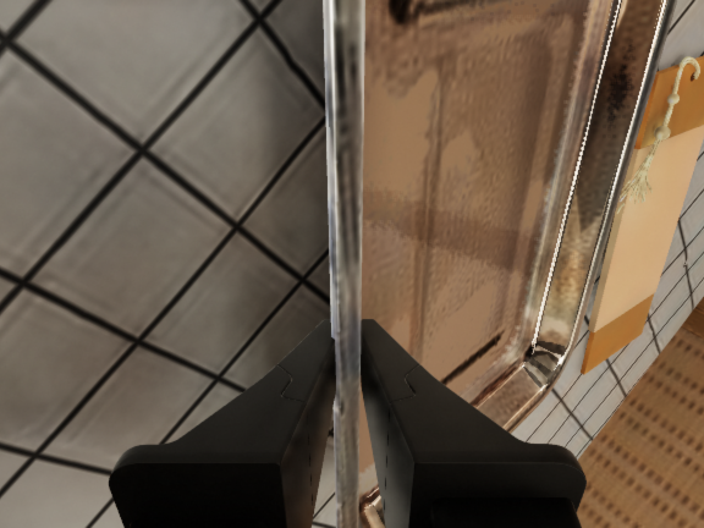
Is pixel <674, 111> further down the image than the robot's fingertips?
No.
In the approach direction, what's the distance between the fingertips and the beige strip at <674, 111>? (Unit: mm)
I'd say 162 millimeters.
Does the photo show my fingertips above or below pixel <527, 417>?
The fingertips appear above pixel <527, 417> in the photo.
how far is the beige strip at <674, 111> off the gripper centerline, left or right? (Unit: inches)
Around 6.8 inches to the right.
